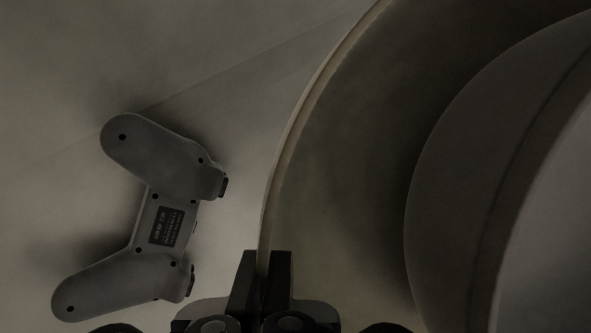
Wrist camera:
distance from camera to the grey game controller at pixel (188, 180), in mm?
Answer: 284 millimetres
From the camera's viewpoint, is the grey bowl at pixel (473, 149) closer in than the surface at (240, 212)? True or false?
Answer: true
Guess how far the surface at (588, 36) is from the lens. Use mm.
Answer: 101 millimetres
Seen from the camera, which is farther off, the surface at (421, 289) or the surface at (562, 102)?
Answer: the surface at (421, 289)
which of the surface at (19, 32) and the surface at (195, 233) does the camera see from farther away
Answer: the surface at (195, 233)
